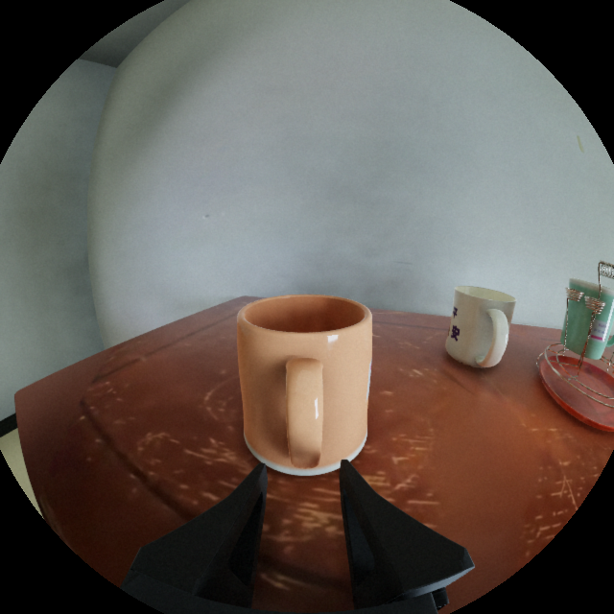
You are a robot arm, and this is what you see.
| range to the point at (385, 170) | 41.6 centimeters |
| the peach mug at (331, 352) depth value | 10.8 centimeters |
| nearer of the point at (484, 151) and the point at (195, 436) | the point at (195, 436) |
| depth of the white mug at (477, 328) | 22.3 centimeters |
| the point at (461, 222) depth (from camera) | 38.3 centimeters |
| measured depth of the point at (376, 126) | 39.0 centimeters |
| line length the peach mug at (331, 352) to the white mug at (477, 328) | 22.1 centimeters |
